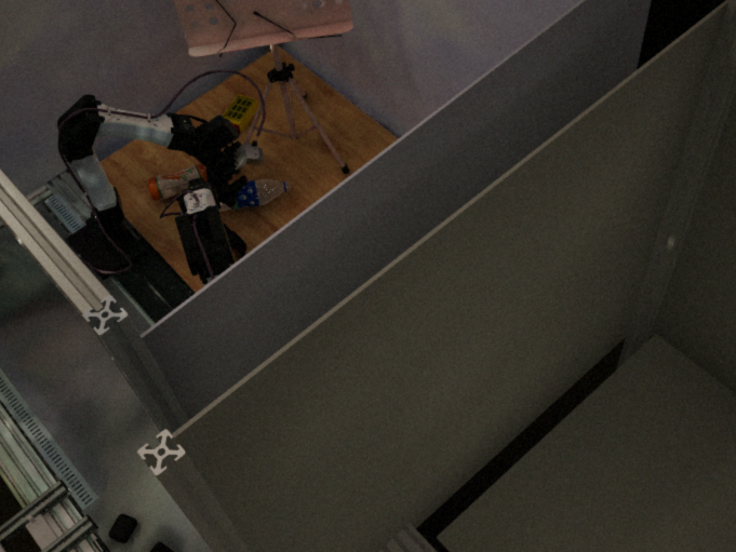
- The spot at pixel (382, 134) is it farther from camera than the spot at pixel (64, 420)? (Y/N)
- Y
- The spot at pixel (94, 269) closer than 400 cm to the lens? (Y/N)
- Y
- camera to the spot at pixel (97, 478) longer than camera to the spot at pixel (101, 280)? (Y/N)
- N
